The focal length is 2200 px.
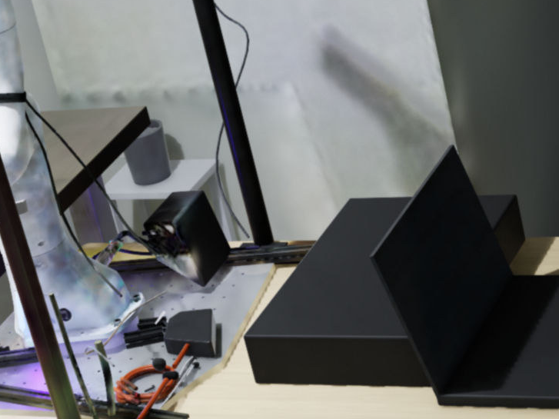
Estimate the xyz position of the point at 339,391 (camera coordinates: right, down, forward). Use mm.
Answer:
(90, 274, 3326)

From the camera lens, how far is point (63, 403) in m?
3.261

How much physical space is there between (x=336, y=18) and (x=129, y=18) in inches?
20.00

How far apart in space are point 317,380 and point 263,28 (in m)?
1.611

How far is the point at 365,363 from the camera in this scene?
10.825ft

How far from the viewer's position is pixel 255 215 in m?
3.809

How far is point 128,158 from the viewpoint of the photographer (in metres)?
4.948

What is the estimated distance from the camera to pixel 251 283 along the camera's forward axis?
369.6 cm

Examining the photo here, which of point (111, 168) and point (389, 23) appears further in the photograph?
point (111, 168)

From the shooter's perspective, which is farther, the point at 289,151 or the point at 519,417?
the point at 289,151

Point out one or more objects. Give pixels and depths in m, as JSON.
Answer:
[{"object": "power brick", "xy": [176, 337], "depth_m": 3.507}, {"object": "orange cord", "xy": [170, 372], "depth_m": 3.422}]

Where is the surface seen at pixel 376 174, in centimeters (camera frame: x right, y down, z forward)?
(21.4, -7.7, 488.2)

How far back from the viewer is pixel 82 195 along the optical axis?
14.325 ft

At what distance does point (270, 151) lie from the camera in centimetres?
496.6

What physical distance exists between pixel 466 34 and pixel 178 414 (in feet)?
5.768

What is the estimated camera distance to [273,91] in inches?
192.37

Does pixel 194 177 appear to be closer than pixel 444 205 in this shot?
No

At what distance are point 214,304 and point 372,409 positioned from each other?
48.8cm
